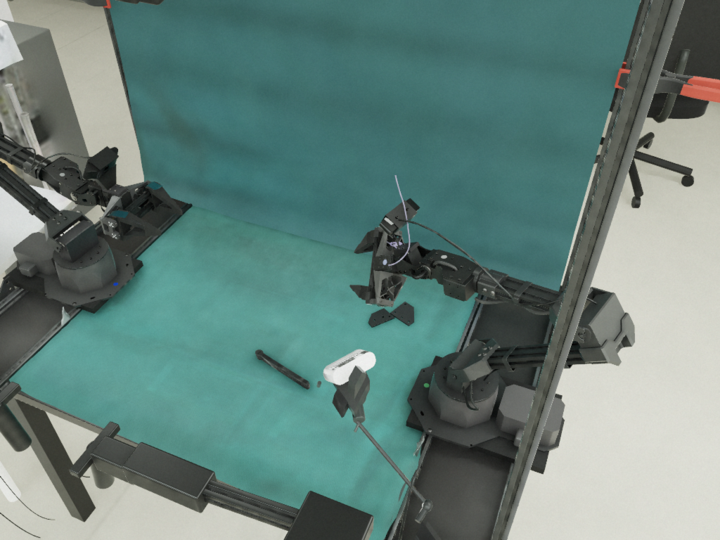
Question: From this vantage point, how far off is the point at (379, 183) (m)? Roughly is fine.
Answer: 1.6 m.

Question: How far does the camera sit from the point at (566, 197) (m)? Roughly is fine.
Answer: 1.4 m.

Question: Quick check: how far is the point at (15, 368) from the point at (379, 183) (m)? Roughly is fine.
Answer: 0.9 m.

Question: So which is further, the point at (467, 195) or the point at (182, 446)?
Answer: The point at (467, 195).

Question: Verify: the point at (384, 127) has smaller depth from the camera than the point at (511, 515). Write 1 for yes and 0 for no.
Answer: 0

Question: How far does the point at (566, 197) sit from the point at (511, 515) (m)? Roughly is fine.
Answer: 0.7 m.

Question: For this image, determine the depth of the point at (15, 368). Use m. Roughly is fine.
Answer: 1.4 m.

